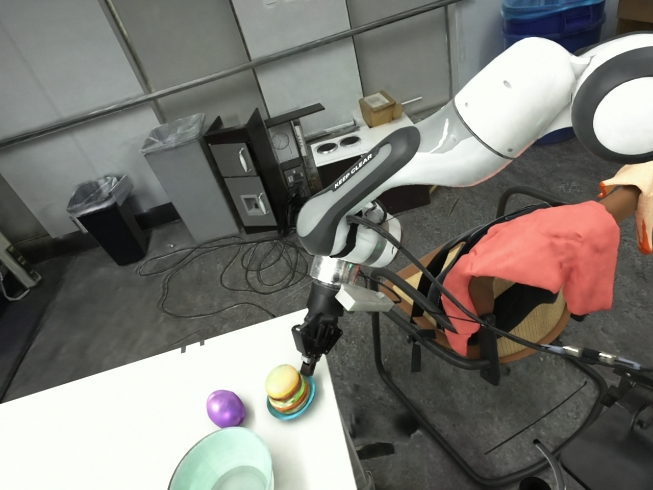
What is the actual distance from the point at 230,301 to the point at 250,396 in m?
1.499

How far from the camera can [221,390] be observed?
771 mm

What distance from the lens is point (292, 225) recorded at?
2654 millimetres

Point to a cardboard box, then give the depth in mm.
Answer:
(375, 115), 2430 mm

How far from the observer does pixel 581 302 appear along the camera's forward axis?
2.563 feet

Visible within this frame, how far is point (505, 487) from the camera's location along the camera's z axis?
1278 mm

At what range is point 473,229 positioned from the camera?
1.002 metres

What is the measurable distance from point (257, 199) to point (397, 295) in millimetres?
1803

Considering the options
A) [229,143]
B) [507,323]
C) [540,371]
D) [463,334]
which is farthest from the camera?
[229,143]

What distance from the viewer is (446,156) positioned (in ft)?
1.683

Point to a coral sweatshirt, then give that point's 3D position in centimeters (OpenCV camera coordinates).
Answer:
(541, 235), at (37.4, -1.6, 72.5)

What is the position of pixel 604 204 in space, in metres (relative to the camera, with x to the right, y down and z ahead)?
(0.500, -0.072, 0.749)

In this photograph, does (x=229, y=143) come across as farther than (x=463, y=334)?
Yes

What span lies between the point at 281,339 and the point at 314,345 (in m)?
0.158

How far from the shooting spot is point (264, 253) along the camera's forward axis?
2.534 m

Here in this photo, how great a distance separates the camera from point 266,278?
234.5 centimetres

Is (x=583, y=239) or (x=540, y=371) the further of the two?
(x=540, y=371)

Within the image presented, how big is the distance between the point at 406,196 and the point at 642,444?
75.68 inches

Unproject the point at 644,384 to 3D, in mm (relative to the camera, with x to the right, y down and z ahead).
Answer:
(511, 224, 669)
